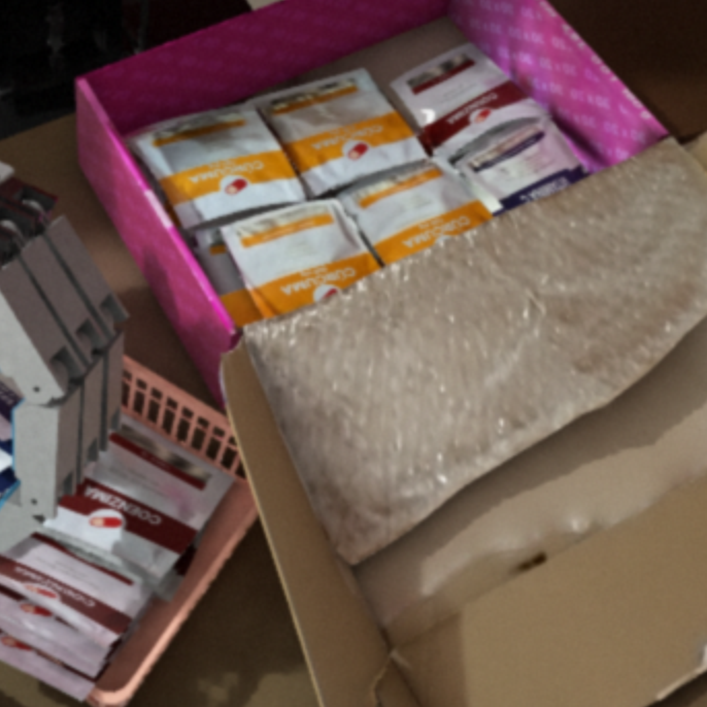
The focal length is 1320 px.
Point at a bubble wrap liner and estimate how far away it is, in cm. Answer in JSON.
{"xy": [415, 343], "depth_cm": 73.7}
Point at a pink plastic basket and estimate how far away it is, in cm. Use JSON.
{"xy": [153, 635], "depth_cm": 70.3}
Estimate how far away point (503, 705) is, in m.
0.686
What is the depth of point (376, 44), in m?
0.971
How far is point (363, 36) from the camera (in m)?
0.955
